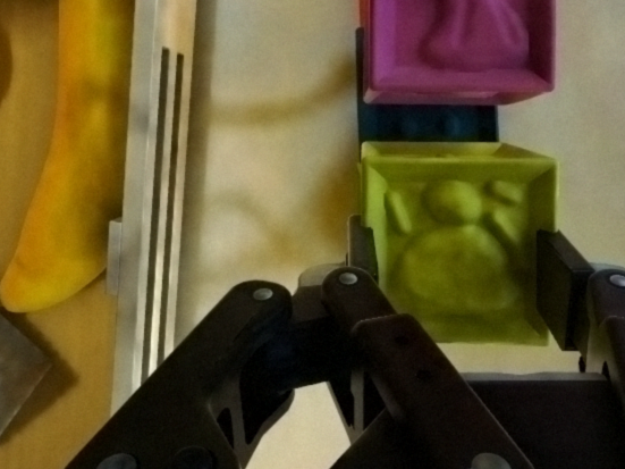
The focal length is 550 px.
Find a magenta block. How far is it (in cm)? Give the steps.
Pixel: (448, 28)
Opposite edges: (364, 4), (555, 6)
Size in pixels = sqrt((555 - 364)**2 + (6 - 4)**2) = 191 px
Actual size ~ 5.5 cm
Depth = focal length * actual size / size in pixels = 550 * 5.5 / 191 = 15.8 cm
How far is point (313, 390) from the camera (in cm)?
27.9
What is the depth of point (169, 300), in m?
0.265
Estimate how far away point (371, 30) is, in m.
0.161
